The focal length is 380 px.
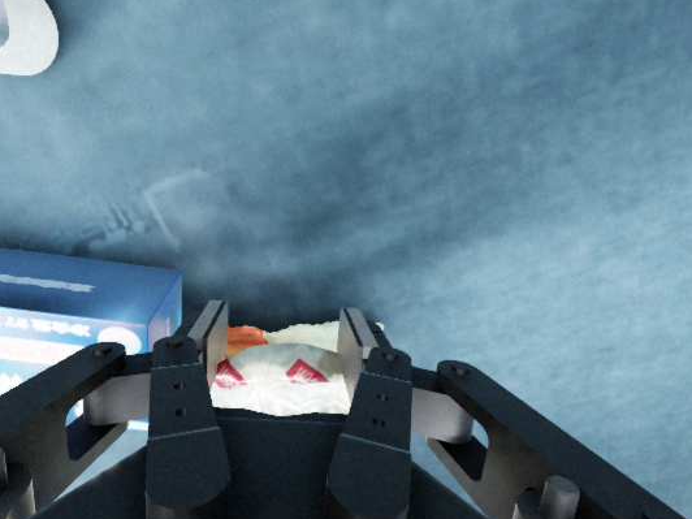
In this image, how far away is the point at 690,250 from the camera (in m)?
0.209

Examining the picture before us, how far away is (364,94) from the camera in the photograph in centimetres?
15.6

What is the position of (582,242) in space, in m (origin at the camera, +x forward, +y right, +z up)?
(0.199, 0.109, 0.008)

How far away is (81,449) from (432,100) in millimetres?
169

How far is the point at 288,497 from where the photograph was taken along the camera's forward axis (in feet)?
0.203

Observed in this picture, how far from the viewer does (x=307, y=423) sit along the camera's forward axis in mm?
81

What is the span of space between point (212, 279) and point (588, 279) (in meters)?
0.187

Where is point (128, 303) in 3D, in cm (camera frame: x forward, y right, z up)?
(14.0, -8.8, -1.8)

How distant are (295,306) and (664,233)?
7.00 inches

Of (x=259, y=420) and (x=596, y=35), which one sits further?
(x=596, y=35)

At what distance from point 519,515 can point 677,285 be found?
195mm

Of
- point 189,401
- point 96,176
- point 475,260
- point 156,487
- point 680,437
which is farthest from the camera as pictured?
point 680,437

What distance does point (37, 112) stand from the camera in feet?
0.450

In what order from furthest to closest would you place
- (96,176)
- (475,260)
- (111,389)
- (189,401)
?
(475,260) > (96,176) > (111,389) > (189,401)

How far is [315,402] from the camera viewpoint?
0.152 metres

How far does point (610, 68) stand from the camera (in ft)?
0.550

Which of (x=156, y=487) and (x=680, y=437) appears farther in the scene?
(x=680, y=437)

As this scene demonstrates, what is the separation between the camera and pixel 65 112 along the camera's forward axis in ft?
0.457

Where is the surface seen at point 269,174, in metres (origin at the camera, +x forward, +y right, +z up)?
(0.163, -0.035, 0.038)

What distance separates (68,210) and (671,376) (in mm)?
330

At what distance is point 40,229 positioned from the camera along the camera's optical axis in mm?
156

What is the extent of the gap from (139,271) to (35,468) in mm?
107

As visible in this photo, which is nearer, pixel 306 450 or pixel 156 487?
pixel 156 487
